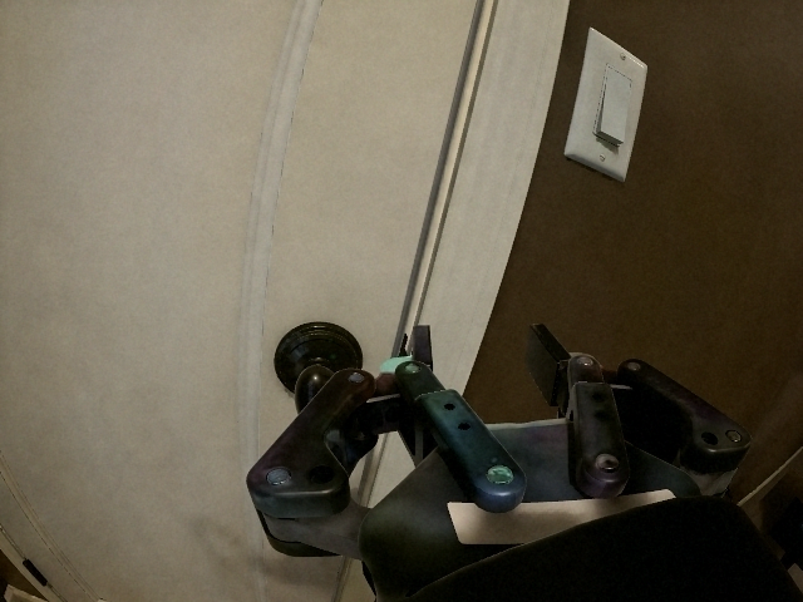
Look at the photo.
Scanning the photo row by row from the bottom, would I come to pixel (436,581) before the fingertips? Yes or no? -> Yes.
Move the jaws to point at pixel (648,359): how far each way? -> 26.3 cm right, 12.0 cm down.
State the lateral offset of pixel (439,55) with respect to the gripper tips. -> 1.2 cm left.
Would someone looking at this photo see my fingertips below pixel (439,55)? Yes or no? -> Yes.
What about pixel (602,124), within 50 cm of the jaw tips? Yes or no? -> Yes.
